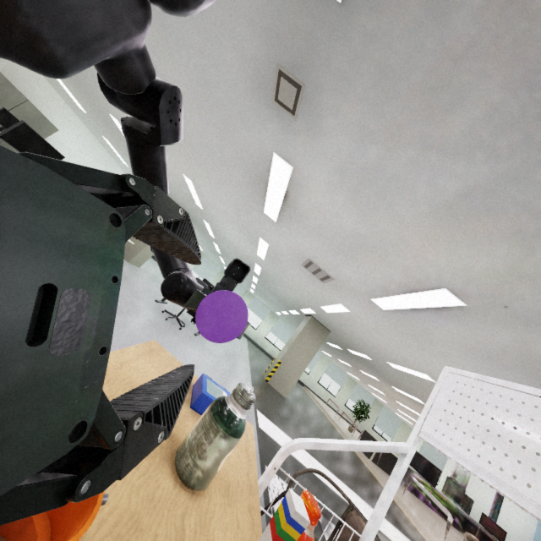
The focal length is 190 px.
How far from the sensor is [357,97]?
1.219 meters

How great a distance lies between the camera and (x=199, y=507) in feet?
0.810

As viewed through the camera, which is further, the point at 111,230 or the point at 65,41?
the point at 65,41

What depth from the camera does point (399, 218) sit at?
1.675m

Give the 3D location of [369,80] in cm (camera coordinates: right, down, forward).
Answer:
(57.8, -110.4, 112.0)

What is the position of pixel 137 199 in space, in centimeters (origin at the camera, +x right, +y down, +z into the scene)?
(-7.2, -3.9, 10.5)

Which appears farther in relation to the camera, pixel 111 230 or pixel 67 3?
pixel 67 3

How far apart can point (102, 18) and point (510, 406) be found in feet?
3.010

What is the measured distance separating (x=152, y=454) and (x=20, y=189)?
0.360 meters

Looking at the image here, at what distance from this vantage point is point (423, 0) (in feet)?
2.680

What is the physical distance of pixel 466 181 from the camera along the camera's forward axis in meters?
1.186

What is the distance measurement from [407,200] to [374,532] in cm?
178.1

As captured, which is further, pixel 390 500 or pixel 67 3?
pixel 390 500

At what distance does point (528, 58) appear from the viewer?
0.767m

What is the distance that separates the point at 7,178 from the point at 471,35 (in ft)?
5.011

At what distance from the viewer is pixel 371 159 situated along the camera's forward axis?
144.8 cm

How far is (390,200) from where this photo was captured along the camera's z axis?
1600 mm
